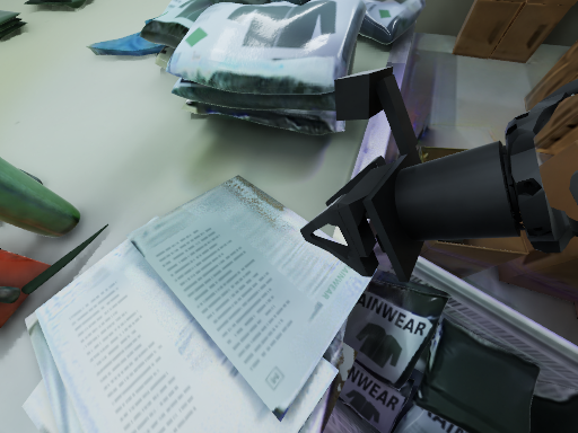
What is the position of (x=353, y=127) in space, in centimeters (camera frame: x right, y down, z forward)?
(13.3, -18.1, 43.3)

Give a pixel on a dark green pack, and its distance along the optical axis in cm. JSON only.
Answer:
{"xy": [478, 379], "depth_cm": 63.2}

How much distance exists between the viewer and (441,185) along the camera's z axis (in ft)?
0.414

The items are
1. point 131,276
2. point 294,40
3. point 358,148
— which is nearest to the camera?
point 131,276

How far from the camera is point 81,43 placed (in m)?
0.716

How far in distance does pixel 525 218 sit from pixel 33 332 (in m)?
0.478

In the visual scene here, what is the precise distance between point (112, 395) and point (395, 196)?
0.335 metres

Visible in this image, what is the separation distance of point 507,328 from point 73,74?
1.475 meters

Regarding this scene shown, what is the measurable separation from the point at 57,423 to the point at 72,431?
21mm

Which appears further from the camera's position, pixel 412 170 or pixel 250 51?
pixel 250 51

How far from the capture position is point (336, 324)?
243 mm

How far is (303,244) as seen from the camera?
0.998 feet

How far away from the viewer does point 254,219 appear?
0.325 metres

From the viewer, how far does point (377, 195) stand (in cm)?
13.2

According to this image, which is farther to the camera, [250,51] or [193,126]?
[193,126]

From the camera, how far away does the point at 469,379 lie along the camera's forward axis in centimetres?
63.4

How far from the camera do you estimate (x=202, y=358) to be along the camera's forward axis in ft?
0.766

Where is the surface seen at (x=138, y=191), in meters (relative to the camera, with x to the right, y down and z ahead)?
(-0.270, -0.045, 0.379)
